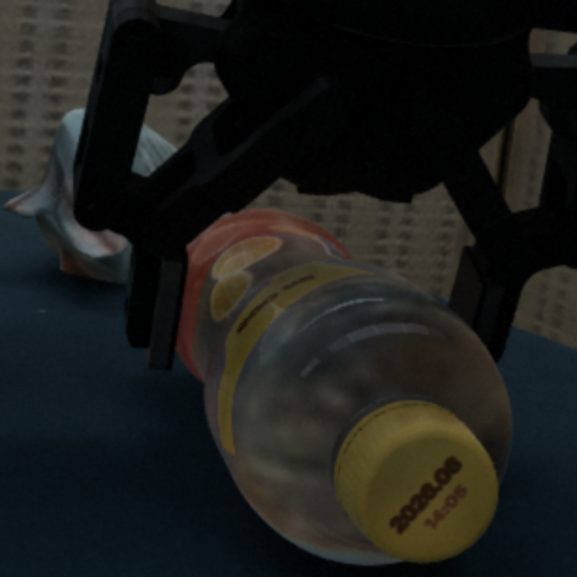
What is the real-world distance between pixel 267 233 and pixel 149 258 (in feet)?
0.222

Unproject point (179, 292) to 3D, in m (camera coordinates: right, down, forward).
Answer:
(-0.029, 0.001, 0.379)

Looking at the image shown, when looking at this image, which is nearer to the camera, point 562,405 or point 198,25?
point 198,25

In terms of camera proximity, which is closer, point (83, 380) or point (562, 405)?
point (83, 380)

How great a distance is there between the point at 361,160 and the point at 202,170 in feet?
0.136

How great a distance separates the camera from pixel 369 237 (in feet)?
3.739

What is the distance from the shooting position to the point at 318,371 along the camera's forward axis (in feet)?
1.004

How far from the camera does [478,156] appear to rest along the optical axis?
14.23 inches

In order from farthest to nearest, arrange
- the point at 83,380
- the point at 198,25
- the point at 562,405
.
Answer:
the point at 562,405, the point at 83,380, the point at 198,25

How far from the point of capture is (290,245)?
0.419m

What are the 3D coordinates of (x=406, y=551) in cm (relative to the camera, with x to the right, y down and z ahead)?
(2.4, 5.2, 28.2)

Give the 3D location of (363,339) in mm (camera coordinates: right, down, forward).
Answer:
(16, 11, 308)

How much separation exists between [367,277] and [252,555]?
7.1 centimetres

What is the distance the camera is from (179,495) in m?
0.371

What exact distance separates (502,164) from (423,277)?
0.381ft

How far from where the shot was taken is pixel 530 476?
0.421 meters

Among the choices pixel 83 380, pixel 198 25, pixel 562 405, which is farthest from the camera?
pixel 562 405

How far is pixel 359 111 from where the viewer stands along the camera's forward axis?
35.7 cm

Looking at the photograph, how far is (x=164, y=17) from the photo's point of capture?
13.52 inches

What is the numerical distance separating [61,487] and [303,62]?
0.126 m

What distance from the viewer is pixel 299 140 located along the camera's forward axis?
0.352 meters
